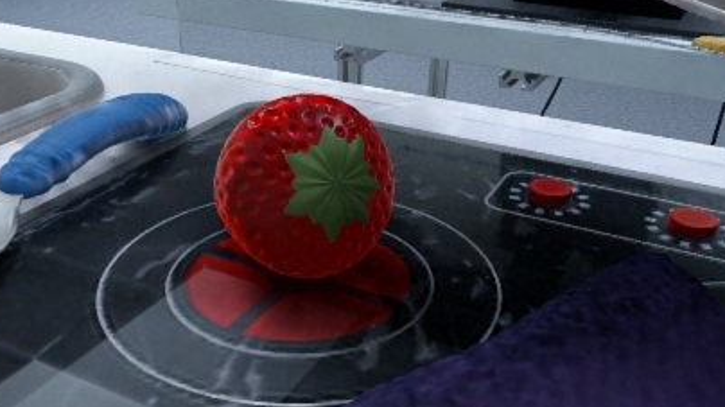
[request] Before I do anything, I need to know how wide the strawberry is. [m] Leave out the unit.
[reply] 0.038
